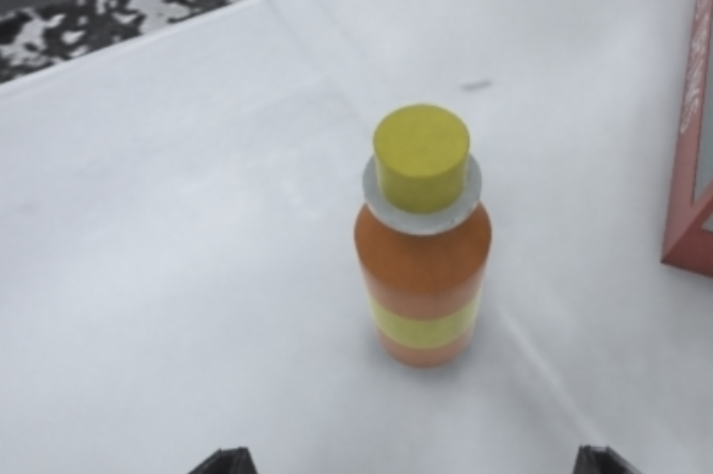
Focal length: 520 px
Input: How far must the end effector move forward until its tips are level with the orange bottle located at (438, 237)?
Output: 1.8 in
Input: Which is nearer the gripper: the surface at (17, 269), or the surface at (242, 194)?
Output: the surface at (242, 194)
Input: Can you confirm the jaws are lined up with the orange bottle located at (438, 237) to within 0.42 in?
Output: nope
